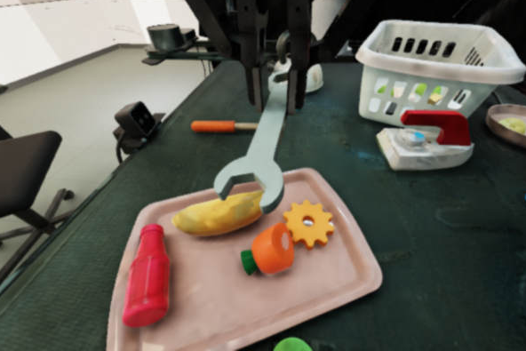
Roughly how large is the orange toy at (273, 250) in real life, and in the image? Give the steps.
Physical span ≈ 5.0 cm
Edges: (243, 265), (292, 241)
Span in the image = sqrt((292 - 243)^2 + (265 - 241)^2) = 55 px
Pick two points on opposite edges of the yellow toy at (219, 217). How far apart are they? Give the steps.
Physical span ≈ 3.4 cm
Edges: (215, 199), (223, 232)
Span in the image = sqrt((223 - 215)^2 + (232 - 199)^2) = 34 px
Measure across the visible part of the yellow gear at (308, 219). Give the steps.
Physical span ≈ 4.4 cm
Edges: (303, 203), (316, 243)
Span in the image = sqrt((316 - 303)^2 + (243 - 203)^2) = 42 px
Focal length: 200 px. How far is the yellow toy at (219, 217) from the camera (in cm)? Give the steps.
Distance from the camera = focal length * physical span / span in the image = 200 * 3.4 / 34 = 20.0 cm
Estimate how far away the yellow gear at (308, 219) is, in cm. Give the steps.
Distance from the camera = focal length * physical span / span in the image = 200 * 4.4 / 42 = 21.0 cm
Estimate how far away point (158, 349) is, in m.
0.15
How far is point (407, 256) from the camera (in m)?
0.20
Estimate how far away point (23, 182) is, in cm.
69.1
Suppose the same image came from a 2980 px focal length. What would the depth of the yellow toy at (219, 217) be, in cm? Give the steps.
Distance from the camera = focal length * physical span / span in the image = 2980 * 3.4 / 34 = 298.0 cm
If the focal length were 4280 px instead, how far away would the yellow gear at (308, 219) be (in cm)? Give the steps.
Distance from the camera = focal length * physical span / span in the image = 4280 * 4.4 / 42 = 448.4 cm
